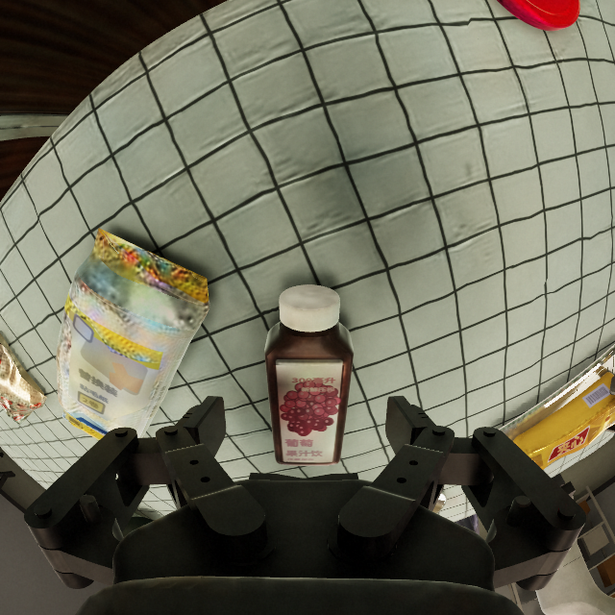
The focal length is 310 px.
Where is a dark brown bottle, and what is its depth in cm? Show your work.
Pixel: (311, 428)
Edge pixels: (268, 393), (348, 393)
Size in pixels = 348 - 268 = 80 px
Physical size ≈ 5.5 cm
Distance = focal length * physical size / size in pixels = 310 * 5.5 / 80 = 21.3 cm
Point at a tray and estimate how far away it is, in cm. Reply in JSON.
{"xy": [587, 381], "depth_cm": 25.8}
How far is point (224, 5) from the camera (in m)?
0.119
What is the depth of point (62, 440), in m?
0.309
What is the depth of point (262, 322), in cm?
22.0
